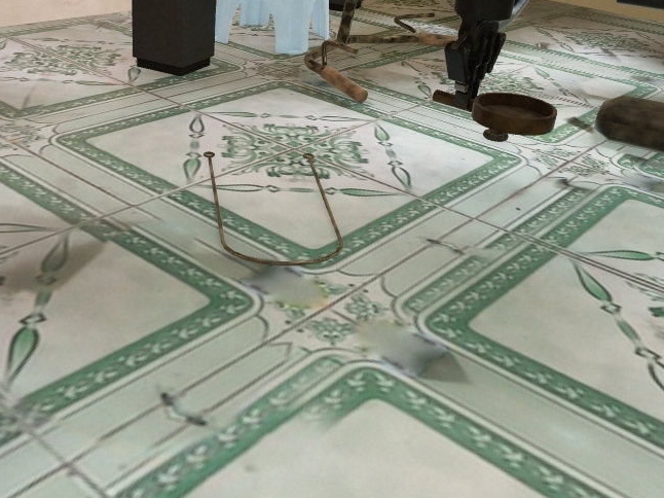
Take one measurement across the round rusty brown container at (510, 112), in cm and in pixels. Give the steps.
Actual size: about 11.5 cm
Opposite edges: (469, 104), (554, 121)
Size in pixels = sqrt((554 - 469)^2 + (121 - 104)^2) = 87 px
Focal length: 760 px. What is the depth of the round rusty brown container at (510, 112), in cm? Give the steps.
Distance = focal length * actual size / size in pixels = 760 * 11.5 / 87 = 100.5 cm
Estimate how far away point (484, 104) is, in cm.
107.0
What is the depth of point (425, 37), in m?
1.722
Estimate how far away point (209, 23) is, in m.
1.455
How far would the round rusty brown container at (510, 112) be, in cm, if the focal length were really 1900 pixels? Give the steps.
Distance = focal length * actual size / size in pixels = 1900 * 11.5 / 87 = 251.1 cm
